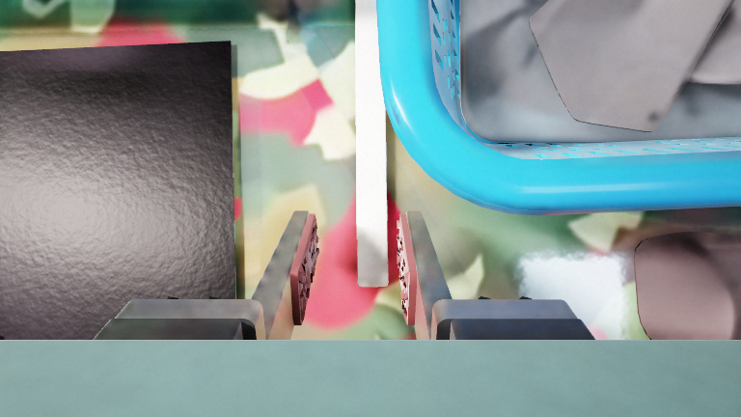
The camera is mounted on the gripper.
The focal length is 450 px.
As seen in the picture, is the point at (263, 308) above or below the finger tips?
Below

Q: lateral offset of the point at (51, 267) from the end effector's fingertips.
Left 11.6 cm

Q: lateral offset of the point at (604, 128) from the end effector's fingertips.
Right 8.9 cm

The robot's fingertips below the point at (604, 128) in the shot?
Yes

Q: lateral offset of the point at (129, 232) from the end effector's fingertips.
Left 8.8 cm

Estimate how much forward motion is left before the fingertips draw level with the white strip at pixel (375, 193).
2.2 cm

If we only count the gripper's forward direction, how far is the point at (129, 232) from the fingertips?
1.6 cm

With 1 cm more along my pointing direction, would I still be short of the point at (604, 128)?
Yes

